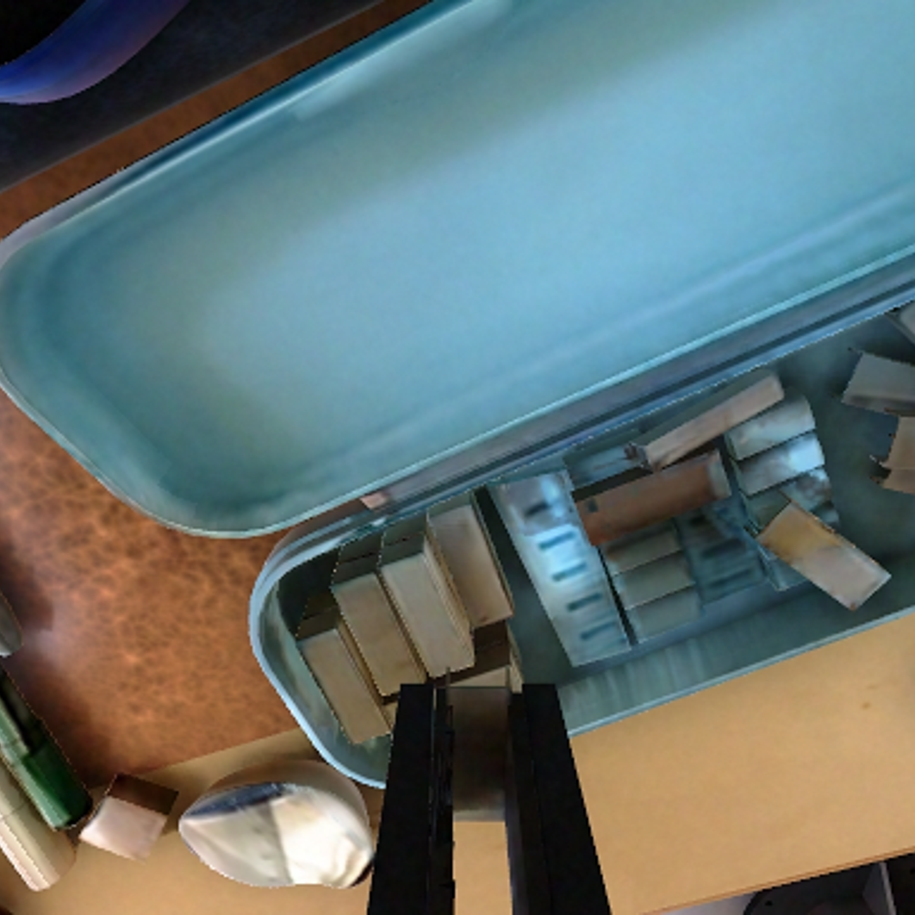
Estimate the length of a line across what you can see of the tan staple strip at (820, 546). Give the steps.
Physical size ≈ 1.3 cm
Edges: (800, 573), (833, 529)
Size in the image = √((833 - 800)² + (573 - 529)²) = 55 px
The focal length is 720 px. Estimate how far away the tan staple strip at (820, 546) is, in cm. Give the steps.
Distance = focal length · physical size / size in the image = 720 · 1.3 / 55 = 17.0 cm
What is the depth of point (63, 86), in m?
0.093
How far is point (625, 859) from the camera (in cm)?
22.4
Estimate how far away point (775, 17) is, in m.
0.117
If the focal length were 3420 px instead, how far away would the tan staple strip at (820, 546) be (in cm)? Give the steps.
Distance = focal length · physical size / size in the image = 3420 · 1.3 / 55 = 80.8 cm
